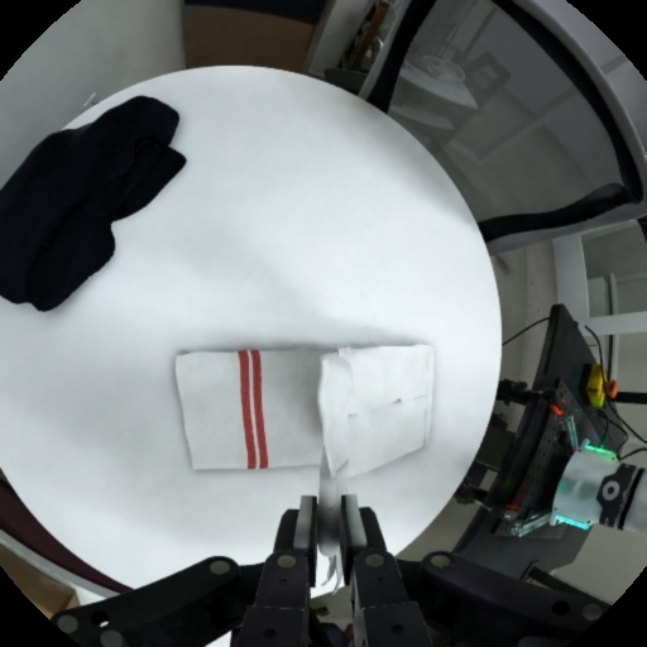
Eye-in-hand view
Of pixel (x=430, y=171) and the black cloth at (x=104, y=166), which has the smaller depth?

the black cloth at (x=104, y=166)

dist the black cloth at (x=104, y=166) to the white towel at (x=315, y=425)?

roughly 0.42 m

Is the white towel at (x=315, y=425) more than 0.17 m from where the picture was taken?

yes

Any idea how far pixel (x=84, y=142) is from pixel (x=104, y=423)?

roughly 0.37 m

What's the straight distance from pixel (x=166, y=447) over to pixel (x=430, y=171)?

roughly 0.57 m

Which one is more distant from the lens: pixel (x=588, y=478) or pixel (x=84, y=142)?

pixel (x=588, y=478)

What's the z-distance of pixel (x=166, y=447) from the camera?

roughly 0.27 m

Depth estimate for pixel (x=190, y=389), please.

roughly 0.28 m

